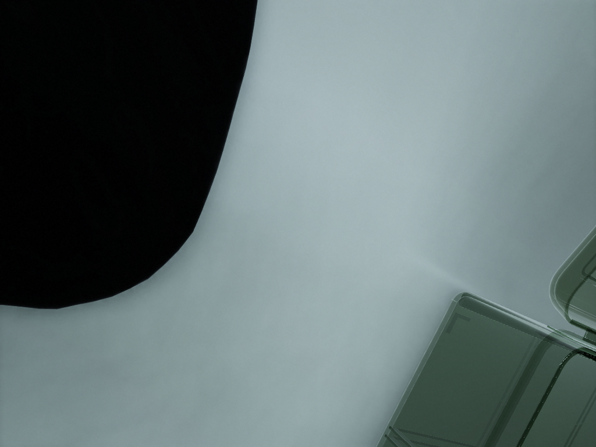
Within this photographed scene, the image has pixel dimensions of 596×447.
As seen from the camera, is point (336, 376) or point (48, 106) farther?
point (336, 376)

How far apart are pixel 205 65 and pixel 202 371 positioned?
0.090 m

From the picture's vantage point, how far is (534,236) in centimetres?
24.8

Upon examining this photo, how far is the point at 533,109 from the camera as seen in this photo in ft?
0.747

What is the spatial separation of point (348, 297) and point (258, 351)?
0.033m

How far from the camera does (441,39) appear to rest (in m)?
0.201

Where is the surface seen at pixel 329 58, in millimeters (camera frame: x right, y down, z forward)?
(8, -44, 185)

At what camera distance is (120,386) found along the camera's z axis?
18.5 cm

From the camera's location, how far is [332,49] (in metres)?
0.184

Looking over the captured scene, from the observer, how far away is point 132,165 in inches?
5.73

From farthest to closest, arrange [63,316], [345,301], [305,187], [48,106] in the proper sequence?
1. [345,301]
2. [305,187]
3. [63,316]
4. [48,106]

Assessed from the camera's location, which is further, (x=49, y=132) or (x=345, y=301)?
(x=345, y=301)

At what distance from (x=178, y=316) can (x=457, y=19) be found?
0.117 m

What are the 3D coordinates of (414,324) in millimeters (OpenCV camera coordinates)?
(39, 34, 232)

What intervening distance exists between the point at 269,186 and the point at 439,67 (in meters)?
0.063

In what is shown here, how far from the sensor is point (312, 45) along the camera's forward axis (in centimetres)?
18.1

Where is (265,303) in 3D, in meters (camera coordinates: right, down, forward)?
(-0.009, 0.023, 0.199)

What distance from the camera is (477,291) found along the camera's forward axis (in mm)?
242

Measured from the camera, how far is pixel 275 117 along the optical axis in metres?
0.182

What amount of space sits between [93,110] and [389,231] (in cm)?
10.6

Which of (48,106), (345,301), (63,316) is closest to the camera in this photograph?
(48,106)

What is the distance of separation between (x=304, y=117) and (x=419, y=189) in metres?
0.049

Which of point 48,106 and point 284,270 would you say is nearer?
point 48,106
